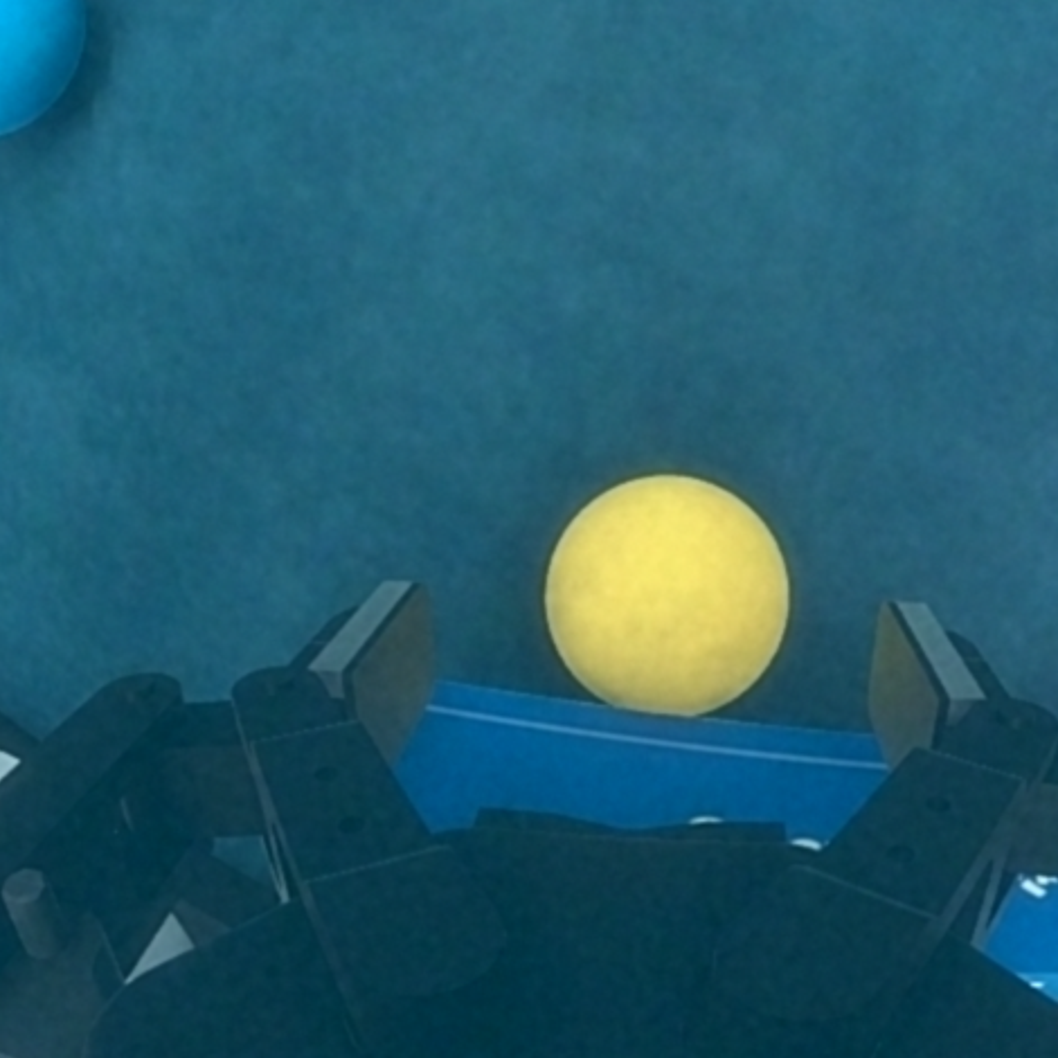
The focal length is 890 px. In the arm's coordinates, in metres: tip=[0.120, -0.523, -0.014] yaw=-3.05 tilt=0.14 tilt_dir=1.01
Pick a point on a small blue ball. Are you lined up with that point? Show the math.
Small blue ball: pixel (5, 64)
Where the gripper would land: (657, 620)
Error right in the picture ≈ -0.147 m
Error up in the picture ≈ 0.110 m
Picture right, in the arm's axes = (cos(yaw), sin(yaw)) = (cos(-3.05), sin(-3.05)) = (-0.996, -0.091)
Picture up, in the arm's axes = (-sin(yaw), cos(yaw)) = (0.091, -0.996)
Move = error right · picture right + error up · picture up = -0.147 · (-0.996, -0.091) + 0.110 · (0.091, -0.996) = (0.156, -0.096) m
Goal = tip + move = (0.120, -0.523) + (0.156, -0.096) = (0.276, -0.619) m
Length of the move = √(0.156² + (-0.096)²) = 0.183 m
Lined up (within 0.02 m)? 0.183 ≥ 0.02, so no
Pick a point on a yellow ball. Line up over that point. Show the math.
Yellow ball: pixel (710, 611)
Where the gripper would land: (657, 620)
Error right in the picture ≈ 0.009 m
Error up in the picture ≈ 0.001 m
Picture right, in the arm's axes = (cos(yaw), sin(yaw)) = (cos(-3.05), sin(-3.05)) = (-0.996, -0.091)
Picture up, in the arm's axes = (-sin(yaw), cos(yaw)) = (0.091, -0.996)
Move = error right · picture right + error up · picture up = 0.009 · (-0.996, -0.091) + 0.001 · (0.091, -0.996) = (-0.009, -0.002) m
Goal = tip + move = (0.120, -0.523) + (-0.009, -0.002) = (0.111, -0.525) m
Length of the move = √((-0.009)² + (-0.002)²) = 0.009 m
Lined up before the move (within 0.02 m)? 0.009 < 0.02, so yes
